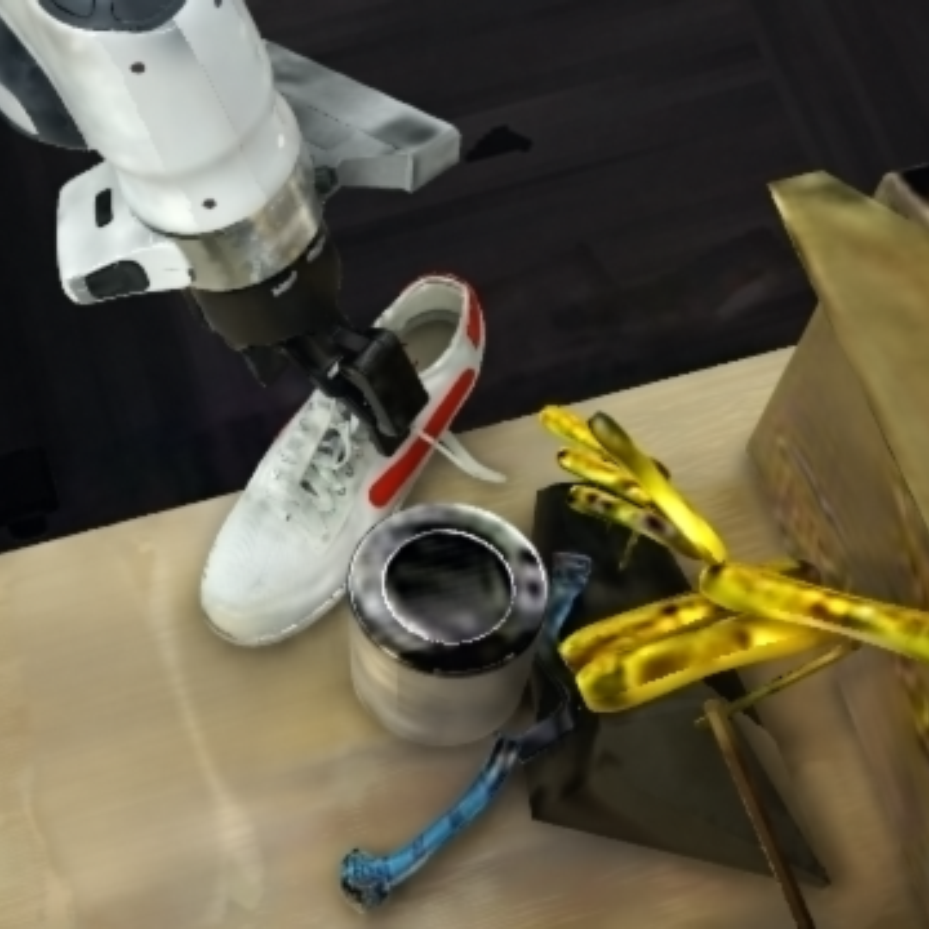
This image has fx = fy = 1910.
Question: i wonder if the hollow metallic cylinder at (489, 597) is wider than 4.6 cm
Yes or no?
Answer: Yes.

Question: I'm wondering how far the silver cylinder at (437, 716) is from the yellow speckled rod at (798, 602). Round it. Answer in a sentence.
Answer: The direct distance between the yellow speckled rod at (798, 602) and the silver cylinder at (437, 716) works out to 22 cm.

Question: the yellow speckled rod at (798, 602) vs the silver cylinder at (437, 716), which is further away
Answer in a sentence.
Answer: For the yellow speckled rod at (798, 602) versus the silver cylinder at (437, 716), the deeper object is the silver cylinder.

Question: How far is the hollow metallic cylinder at (489, 597) away from the yellow spotted rod at (718, 641)? Round it. Answer in a sentence.
Answer: The hollow metallic cylinder at (489, 597) and the yellow spotted rod at (718, 641) sit about 12 cm from each other.

Question: Compute the depth of the yellow spotted rod at (718, 641) in camera coordinates. Round it. Answer in a sentence.
Answer: The yellow spotted rod at (718, 641) is at a depth of 89 cm.

